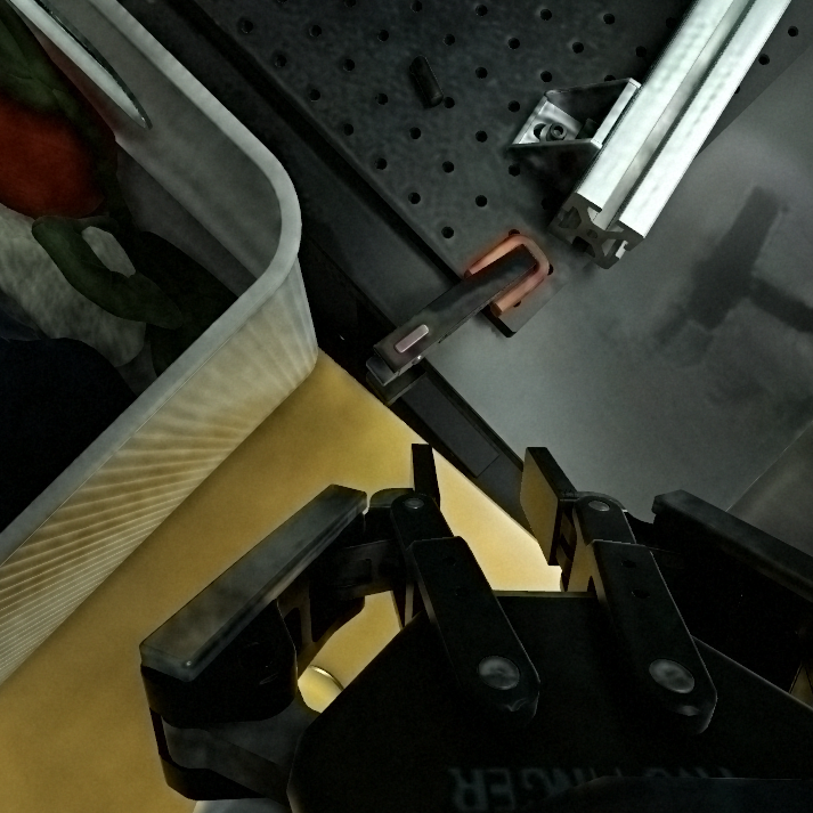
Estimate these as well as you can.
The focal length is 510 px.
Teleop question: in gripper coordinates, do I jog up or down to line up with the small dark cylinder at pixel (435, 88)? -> up
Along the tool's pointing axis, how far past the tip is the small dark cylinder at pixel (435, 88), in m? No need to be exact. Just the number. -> 0.16
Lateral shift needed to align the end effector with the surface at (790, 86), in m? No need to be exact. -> right by 0.21
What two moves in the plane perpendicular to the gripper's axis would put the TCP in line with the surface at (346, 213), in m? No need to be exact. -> left by 0.06 / up by 0.08
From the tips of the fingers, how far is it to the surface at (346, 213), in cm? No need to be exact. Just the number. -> 18
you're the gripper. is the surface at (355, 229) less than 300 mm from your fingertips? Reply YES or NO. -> YES
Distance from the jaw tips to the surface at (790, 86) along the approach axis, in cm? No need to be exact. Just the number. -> 20
